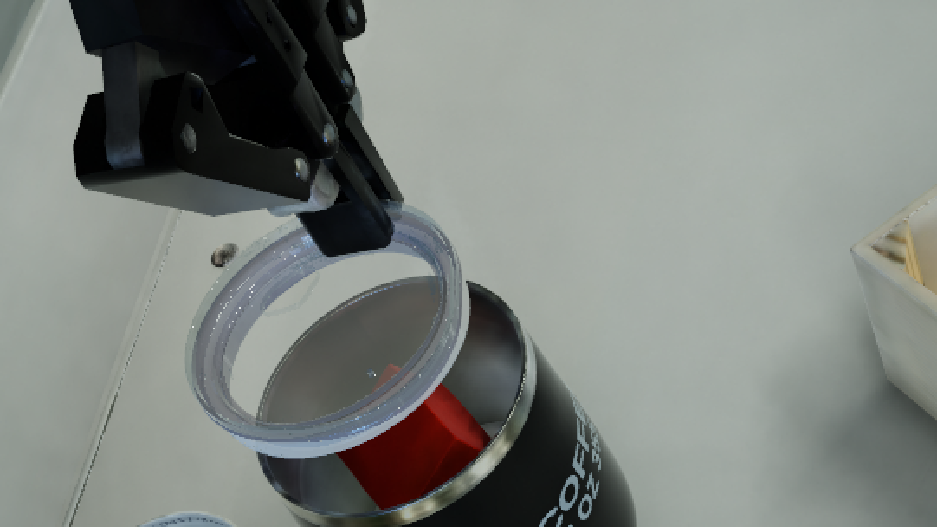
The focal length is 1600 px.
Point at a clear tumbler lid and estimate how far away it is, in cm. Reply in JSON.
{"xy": [409, 338], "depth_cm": 41.0}
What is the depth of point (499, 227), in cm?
61.9
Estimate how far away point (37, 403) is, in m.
0.618
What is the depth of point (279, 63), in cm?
37.5
